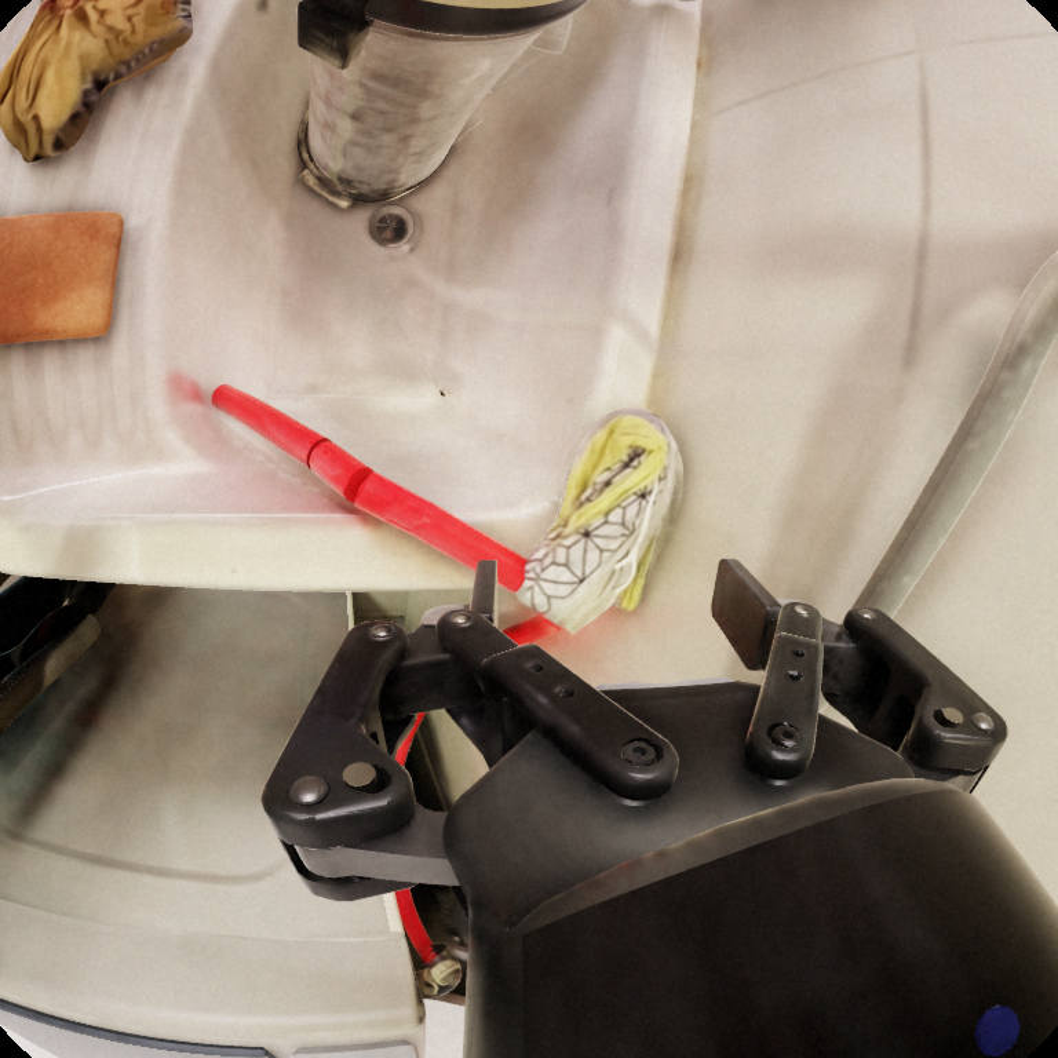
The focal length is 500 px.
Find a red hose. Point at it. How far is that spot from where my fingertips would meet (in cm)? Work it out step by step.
Where the fingertips would meet: at (606, 575), depth ≈ 17.0 cm
Red hose: at (409, 514), depth ≈ 24.2 cm
Ahead = object depth - fingertip depth = 24.2 - 17.0 = 7.2 cm
Right of the fingertips ≈ -8.5 cm
Down from the fingertips ≈ -2.3 cm
Distance = sqrt(ahead^2 + right^2 + down^2) = sqrt(7.2^2 + (-8.5)^2 + (-2.3)^2) = 11.4 cm
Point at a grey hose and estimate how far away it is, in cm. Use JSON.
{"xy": [1036, 325], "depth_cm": 7.3}
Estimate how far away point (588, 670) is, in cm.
35.4
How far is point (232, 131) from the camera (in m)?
0.230
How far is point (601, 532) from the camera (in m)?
0.253
